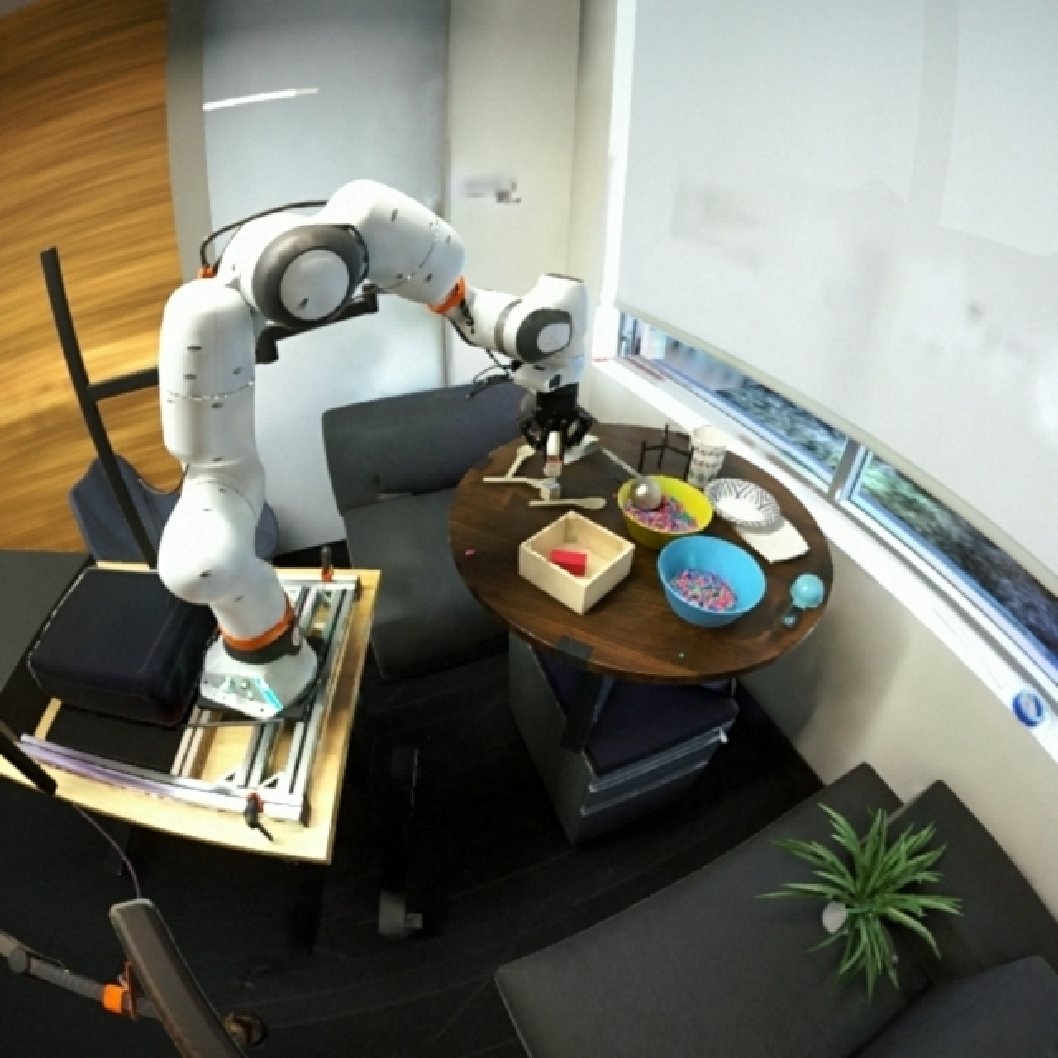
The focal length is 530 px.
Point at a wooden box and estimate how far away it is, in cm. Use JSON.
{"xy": [610, 556], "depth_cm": 87.8}
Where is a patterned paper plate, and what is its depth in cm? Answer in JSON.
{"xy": [733, 509], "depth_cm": 102.6}
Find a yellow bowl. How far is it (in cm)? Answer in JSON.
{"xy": [703, 514], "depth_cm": 93.2}
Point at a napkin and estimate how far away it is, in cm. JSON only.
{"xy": [771, 543], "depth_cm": 93.6}
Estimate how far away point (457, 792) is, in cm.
155.1
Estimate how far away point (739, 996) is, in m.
0.751
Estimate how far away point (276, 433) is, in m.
2.092
